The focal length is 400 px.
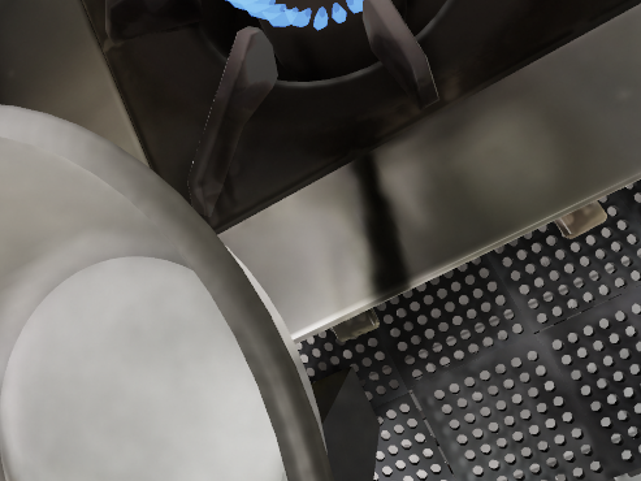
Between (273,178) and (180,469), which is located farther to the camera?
(273,178)

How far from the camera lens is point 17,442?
0.128 m

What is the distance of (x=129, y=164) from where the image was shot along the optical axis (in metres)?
0.061

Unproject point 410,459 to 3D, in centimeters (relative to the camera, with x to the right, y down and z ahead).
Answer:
(19.7, 48.8, 93.5)

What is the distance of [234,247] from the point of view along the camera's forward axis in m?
0.215

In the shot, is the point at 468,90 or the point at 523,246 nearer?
the point at 468,90

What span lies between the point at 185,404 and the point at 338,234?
0.376ft

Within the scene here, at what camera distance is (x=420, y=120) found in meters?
0.204

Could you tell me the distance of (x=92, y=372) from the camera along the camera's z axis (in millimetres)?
120

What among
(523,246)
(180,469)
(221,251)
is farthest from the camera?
(523,246)

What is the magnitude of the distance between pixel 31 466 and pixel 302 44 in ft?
0.882

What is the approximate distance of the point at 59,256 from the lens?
127 millimetres

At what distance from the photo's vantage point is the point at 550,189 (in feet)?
0.622

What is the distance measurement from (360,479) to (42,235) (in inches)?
24.94

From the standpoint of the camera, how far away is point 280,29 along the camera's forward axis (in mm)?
268

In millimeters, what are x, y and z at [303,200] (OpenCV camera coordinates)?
(-10, -22, 210)

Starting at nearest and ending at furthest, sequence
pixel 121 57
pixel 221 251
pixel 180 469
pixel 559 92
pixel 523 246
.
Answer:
pixel 221 251, pixel 180 469, pixel 559 92, pixel 121 57, pixel 523 246

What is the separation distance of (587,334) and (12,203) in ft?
3.414

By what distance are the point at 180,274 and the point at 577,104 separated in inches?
7.50

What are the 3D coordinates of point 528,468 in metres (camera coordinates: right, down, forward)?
(0.427, 0.470, 0.881)

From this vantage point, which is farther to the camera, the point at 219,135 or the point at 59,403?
the point at 219,135

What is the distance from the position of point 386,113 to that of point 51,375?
183mm

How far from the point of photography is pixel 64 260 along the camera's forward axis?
12.8 cm
